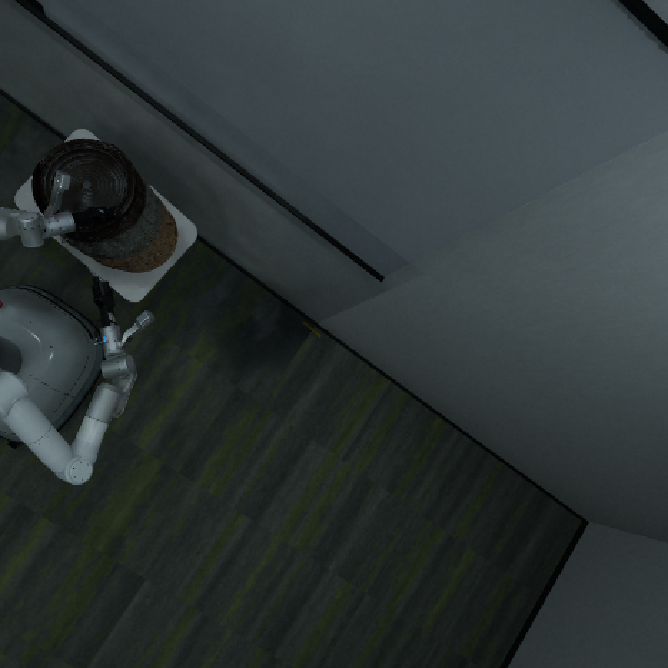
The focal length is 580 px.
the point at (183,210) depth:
2.62 metres.
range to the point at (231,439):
2.76 metres.
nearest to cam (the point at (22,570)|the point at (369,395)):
The point at (22,570).
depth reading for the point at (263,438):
2.81 metres.
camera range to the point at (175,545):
2.61 metres.
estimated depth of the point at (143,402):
2.64 metres.
